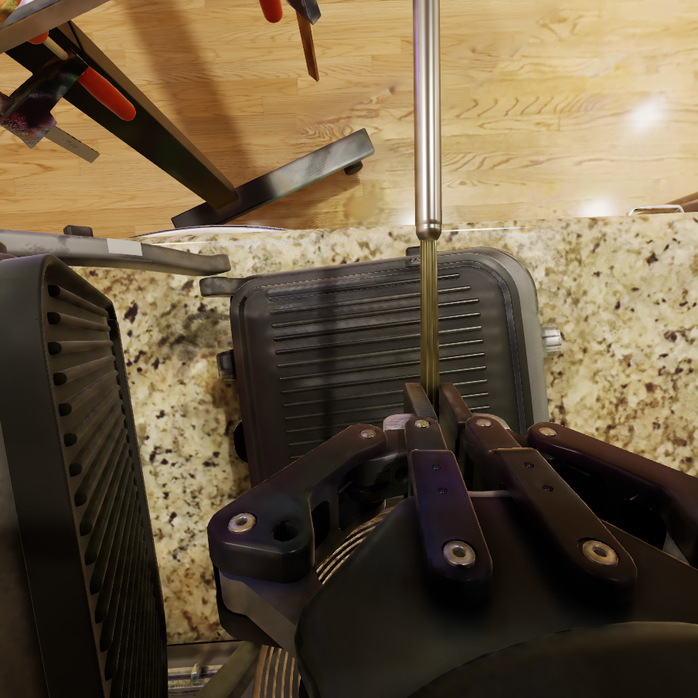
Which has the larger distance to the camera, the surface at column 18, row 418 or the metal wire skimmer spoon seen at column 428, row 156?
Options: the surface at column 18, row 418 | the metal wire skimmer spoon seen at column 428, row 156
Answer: the metal wire skimmer spoon seen at column 428, row 156
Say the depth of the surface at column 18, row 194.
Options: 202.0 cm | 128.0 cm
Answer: 128.0 cm
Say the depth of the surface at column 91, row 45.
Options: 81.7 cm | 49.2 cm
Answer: 49.2 cm
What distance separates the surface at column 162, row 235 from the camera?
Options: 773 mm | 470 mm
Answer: 470 mm
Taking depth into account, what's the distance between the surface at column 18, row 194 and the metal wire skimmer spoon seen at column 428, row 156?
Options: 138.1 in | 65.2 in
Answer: 65.2 in
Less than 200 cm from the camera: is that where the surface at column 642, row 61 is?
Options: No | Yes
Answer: Yes
